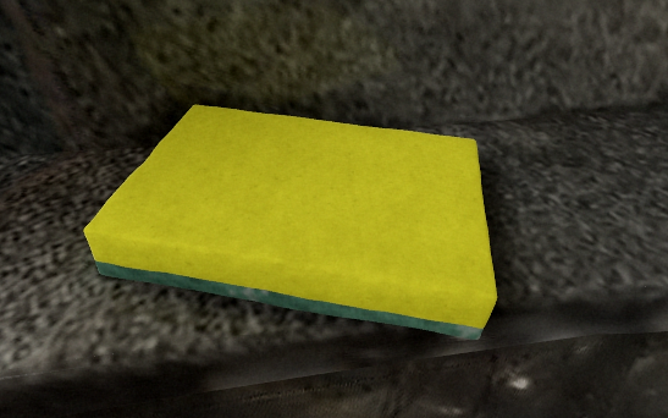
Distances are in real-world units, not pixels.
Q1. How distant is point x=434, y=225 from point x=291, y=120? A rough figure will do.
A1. 7 centimeters

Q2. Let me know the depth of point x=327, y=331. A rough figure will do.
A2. 12 centimeters

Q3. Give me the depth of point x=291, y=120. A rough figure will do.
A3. 17 centimeters

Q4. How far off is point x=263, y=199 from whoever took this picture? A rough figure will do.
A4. 13 centimeters

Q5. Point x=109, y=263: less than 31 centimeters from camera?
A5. Yes

